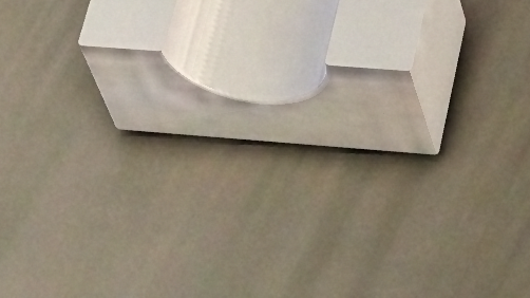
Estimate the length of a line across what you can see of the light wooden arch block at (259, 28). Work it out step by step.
Actual span ≈ 6.8 cm
Opposite edges: (85, 15), (461, 45)
Span in the image = √((461 − 85)² + (45 − 15)²) = 377 px
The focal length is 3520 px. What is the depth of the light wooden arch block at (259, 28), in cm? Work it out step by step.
Distance from the camera = focal length × actual span / span in the image = 3520 × 6.8 / 377 = 63.5 cm
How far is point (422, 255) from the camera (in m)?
0.624
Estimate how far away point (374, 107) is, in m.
0.624
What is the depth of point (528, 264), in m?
0.617
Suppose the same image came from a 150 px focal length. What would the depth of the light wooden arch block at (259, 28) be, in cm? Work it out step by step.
Distance from the camera = focal length × actual span / span in the image = 150 × 6.8 / 377 = 2.7 cm
